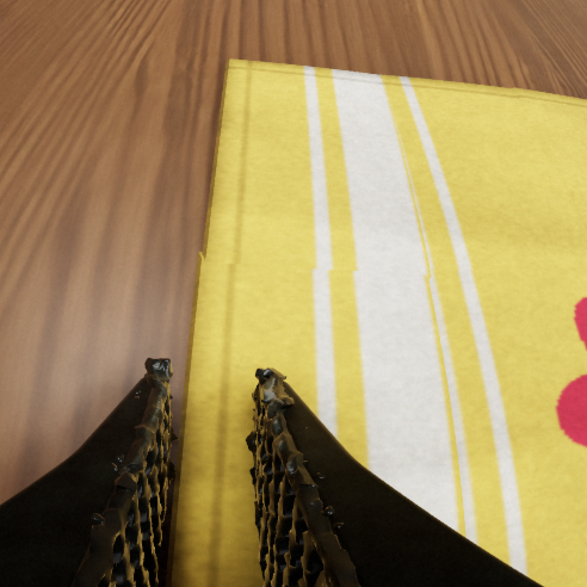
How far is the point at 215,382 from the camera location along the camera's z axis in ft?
0.355

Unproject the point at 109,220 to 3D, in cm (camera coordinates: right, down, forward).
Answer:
(-5.0, -1.9, 12.8)

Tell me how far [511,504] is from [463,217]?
0.082m

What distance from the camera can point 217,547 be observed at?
9.1cm

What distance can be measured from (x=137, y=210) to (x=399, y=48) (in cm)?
13.9

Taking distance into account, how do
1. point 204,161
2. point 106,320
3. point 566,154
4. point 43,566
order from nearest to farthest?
point 43,566
point 106,320
point 204,161
point 566,154

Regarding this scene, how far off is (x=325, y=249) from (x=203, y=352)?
1.66 inches

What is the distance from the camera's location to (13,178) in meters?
0.130

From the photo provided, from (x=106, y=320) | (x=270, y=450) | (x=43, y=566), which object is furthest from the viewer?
(x=106, y=320)

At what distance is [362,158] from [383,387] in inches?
2.88

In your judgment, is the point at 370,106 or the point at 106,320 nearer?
the point at 106,320

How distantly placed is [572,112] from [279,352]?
6.46 inches

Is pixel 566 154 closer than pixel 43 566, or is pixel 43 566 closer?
pixel 43 566

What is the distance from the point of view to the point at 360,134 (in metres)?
0.156

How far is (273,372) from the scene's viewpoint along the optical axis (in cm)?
9.7

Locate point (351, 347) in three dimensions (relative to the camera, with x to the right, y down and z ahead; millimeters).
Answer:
(14, 13, 118)

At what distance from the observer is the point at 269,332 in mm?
116

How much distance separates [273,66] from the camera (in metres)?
0.169

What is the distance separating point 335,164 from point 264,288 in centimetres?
4.9

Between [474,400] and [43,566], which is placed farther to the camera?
[474,400]

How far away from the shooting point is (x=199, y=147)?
147mm

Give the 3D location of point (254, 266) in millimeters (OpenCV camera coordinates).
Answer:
(-10, -7, 125)

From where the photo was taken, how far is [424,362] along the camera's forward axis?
11.8cm
